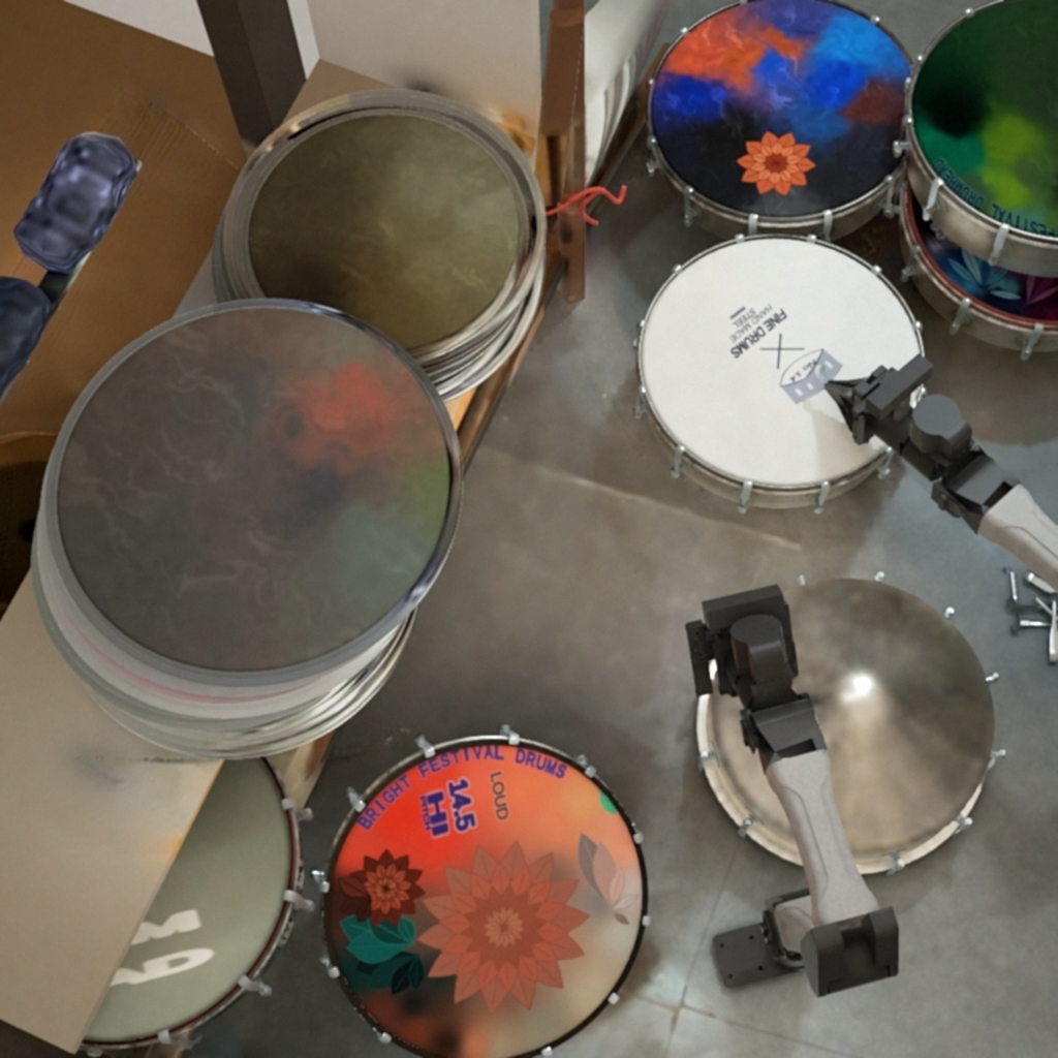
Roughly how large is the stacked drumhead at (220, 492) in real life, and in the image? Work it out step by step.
Physical size: about 44.1 cm
Opposite edges: (45, 492), (462, 492)
Size in the image = 462 - 45 = 417 px
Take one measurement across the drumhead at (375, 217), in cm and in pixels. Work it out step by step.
Physical size: about 33.3 cm
Opposite edges: (261, 173), (520, 274)
Size in the image = sqrt((520 - 261)^2 + (274 - 173)^2) = 278 px
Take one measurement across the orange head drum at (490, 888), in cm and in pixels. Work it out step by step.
Physical size: about 40.2 cm
Opposite edges: (347, 999), (613, 795)
Size in the image = sqrt((613 - 347)^2 + (999 - 795)^2) = 335 px
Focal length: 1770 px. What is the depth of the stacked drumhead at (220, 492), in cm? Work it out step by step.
Distance from the camera = focal length * physical size / size in the image = 1770 * 44.1 / 417 = 187.2 cm
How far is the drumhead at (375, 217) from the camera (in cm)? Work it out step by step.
Distance from the camera = focal length * physical size / size in the image = 1770 * 33.3 / 278 = 212.0 cm
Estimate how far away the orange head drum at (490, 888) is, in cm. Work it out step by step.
Distance from the camera = focal length * physical size / size in the image = 1770 * 40.2 / 335 = 212.4 cm
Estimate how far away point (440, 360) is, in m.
2.01
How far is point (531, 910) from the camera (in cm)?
215.8
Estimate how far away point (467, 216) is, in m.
2.05
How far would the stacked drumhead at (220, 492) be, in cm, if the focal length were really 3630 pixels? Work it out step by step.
Distance from the camera = focal length * physical size / size in the image = 3630 * 44.1 / 417 = 383.9 cm
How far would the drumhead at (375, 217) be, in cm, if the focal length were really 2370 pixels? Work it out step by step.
Distance from the camera = focal length * physical size / size in the image = 2370 * 33.3 / 278 = 283.9 cm
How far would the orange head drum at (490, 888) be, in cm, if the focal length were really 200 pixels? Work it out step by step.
Distance from the camera = focal length * physical size / size in the image = 200 * 40.2 / 335 = 24.0 cm
